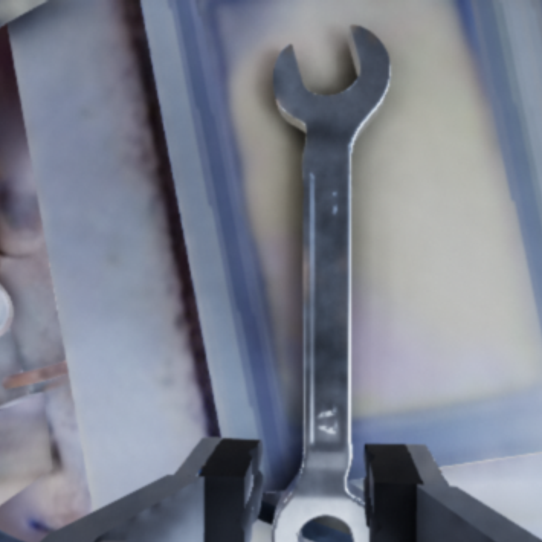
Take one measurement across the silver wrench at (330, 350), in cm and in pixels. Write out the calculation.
True size ~ 13.6 cm
Edge pixels: (330, 515), (332, 94)
Apparent size = sqrt((332 - 330)**2 + (515 - 94)**2) = 421 px
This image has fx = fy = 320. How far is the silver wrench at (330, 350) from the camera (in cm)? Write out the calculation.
Depth = focal length * true size / apparent size = 320 * 13.6 / 421 = 10.3 cm
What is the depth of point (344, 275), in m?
0.103
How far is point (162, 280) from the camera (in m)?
0.122
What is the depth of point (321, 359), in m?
0.104
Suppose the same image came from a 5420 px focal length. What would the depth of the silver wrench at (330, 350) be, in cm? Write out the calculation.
Depth = focal length * true size / apparent size = 5420 * 13.6 / 421 = 175.1 cm
